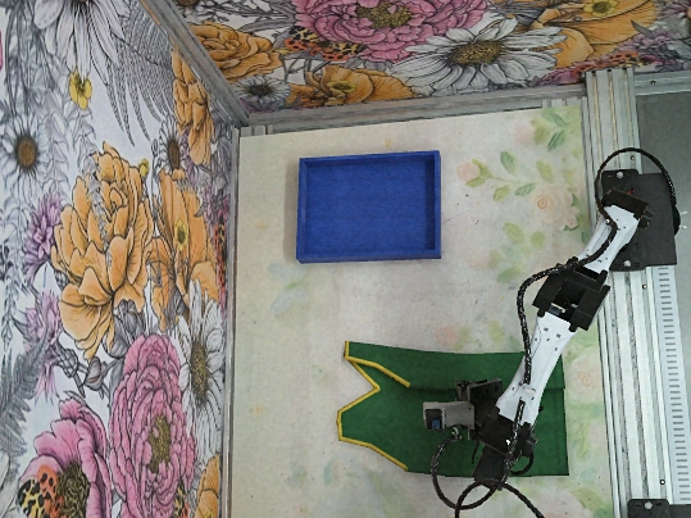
Question: Check which of the spot at pixel (626, 481) and the spot at pixel (135, 500) is farther from the camera.
Answer: The spot at pixel (626, 481)

Question: Check which of the spot at pixel (503, 92) and the spot at pixel (594, 16) is farther from the camera.
Answer: The spot at pixel (503, 92)

Question: Check which of the spot at pixel (477, 5) and the box at pixel (339, 214) is farther from the camera.
Answer: The box at pixel (339, 214)

Question: How far does the spot at pixel (514, 190) lie from the point of view of this shot?
Answer: 1.86 m

Question: Check: the spot at pixel (648, 37) nearer than 3.1 m to camera?
Answer: Yes

Question: Can you estimate how far the box at pixel (339, 214) is from the spot at pixel (503, 92)?
Answer: 0.43 m

Question: Say how far the spot at pixel (648, 37) is from the spot at pixel (477, 5).
Answer: 0.35 m

